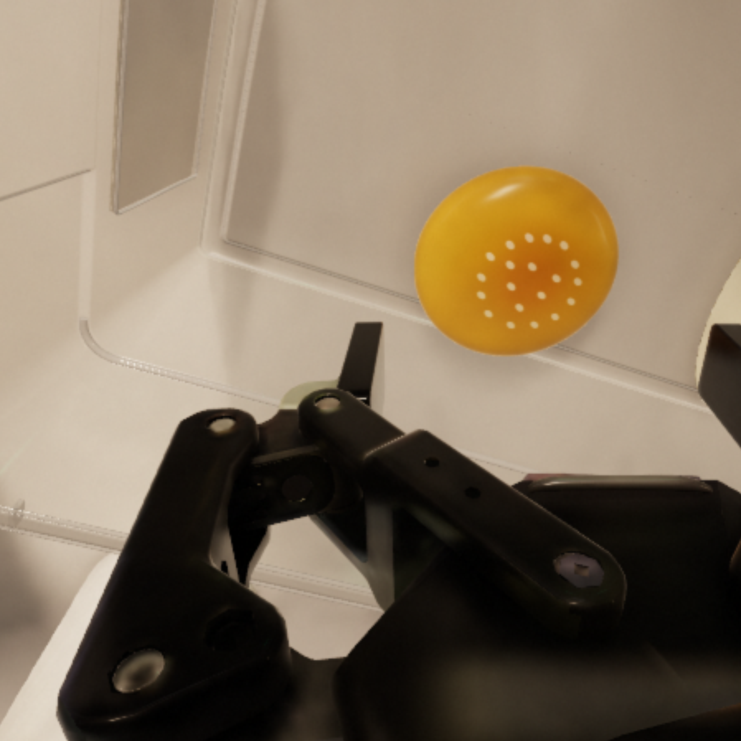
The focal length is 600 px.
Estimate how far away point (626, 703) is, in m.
0.063
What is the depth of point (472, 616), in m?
0.073
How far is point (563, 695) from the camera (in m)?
0.064
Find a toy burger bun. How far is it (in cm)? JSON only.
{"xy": [515, 274], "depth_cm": 20.2}
